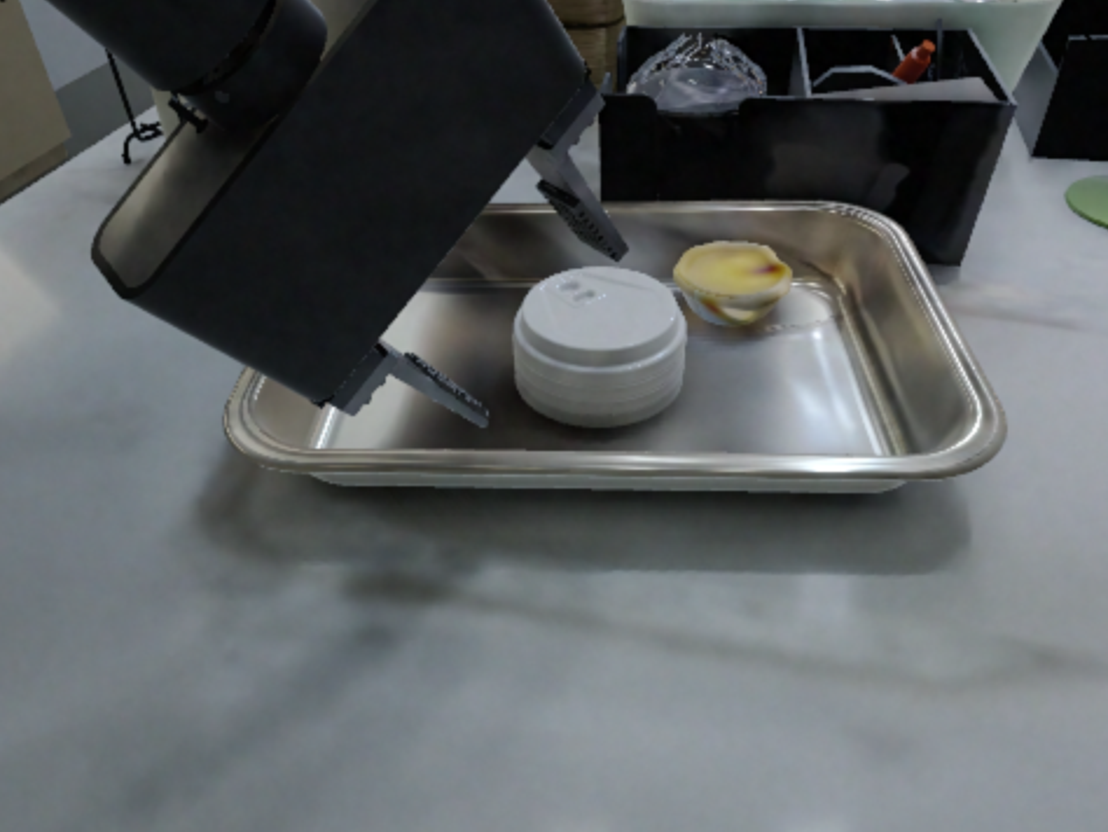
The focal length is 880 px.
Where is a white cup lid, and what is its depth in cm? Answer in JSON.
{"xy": [622, 342], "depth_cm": 43.7}
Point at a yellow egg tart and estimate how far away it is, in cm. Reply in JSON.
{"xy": [744, 281], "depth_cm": 51.9}
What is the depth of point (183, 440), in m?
0.469
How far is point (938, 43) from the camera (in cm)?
59.9
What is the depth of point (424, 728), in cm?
33.2
